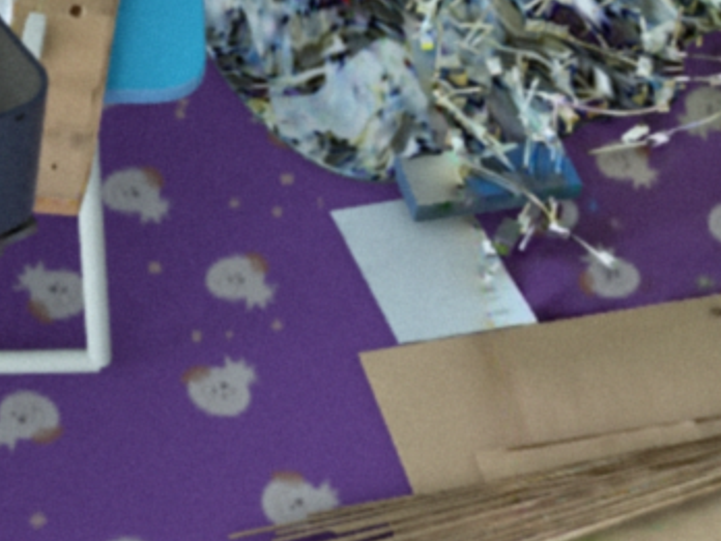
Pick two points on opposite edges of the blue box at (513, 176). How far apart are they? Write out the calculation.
Real size ≈ 11.5 cm
Opposite edges: (400, 190), (575, 169)
Size in the image = sqrt((575 - 400)^2 + (190 - 169)^2) = 176 px
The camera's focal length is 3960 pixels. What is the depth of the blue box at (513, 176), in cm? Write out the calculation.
Depth = focal length * real size / size in the image = 3960 * 11.5 / 176 = 258.8 cm
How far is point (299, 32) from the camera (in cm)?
256.4
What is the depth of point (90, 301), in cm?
234.7
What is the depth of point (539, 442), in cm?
239.4
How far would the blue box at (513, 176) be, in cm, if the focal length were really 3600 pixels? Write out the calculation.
Depth = focal length * real size / size in the image = 3600 * 11.5 / 176 = 235.2 cm
